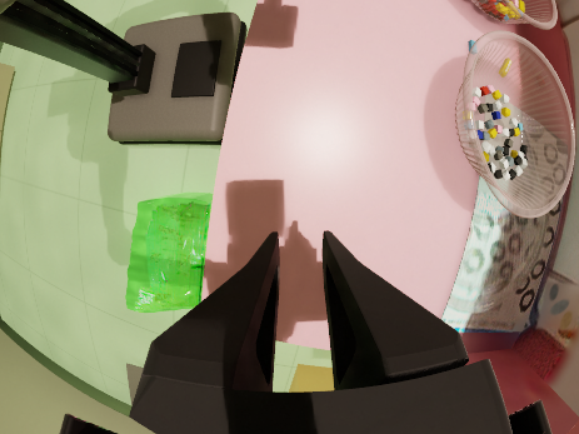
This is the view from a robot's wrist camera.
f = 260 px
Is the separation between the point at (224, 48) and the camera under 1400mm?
Yes

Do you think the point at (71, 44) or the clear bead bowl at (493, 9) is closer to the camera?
The clear bead bowl at (493, 9)

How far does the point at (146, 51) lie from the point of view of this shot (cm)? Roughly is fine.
62cm

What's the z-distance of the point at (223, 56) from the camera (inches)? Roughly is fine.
27in

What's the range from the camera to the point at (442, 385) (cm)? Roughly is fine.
3cm

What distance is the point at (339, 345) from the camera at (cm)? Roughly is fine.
9cm

